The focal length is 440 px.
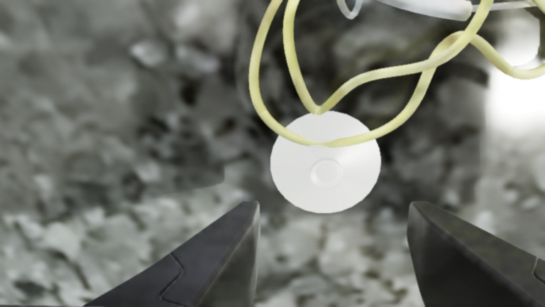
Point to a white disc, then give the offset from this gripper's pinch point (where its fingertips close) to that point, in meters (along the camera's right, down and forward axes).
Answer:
(323, 177), offset (-0.001, -0.011, 0.009)

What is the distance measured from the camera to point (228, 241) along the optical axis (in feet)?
0.267

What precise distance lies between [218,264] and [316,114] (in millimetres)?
59

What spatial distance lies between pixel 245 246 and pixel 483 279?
0.142 feet

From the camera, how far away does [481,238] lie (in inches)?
3.22

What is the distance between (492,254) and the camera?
7.5cm

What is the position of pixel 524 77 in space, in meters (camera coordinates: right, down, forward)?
(0.065, -0.019, 0.112)

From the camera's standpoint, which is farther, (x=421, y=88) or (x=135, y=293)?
(x=421, y=88)

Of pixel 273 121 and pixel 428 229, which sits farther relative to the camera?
pixel 273 121

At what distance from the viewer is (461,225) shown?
8.9 cm

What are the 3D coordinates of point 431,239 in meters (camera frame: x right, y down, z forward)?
(0.033, 0.018, 0.091)

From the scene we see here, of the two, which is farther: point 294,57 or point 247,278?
point 294,57

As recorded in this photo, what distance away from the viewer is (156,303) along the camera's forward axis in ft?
0.197

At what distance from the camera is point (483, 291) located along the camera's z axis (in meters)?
0.072

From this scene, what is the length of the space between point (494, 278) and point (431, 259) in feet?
0.076

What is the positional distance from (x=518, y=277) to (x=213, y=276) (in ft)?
0.153

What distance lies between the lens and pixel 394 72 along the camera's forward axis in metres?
0.105

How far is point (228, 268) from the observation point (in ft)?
0.249
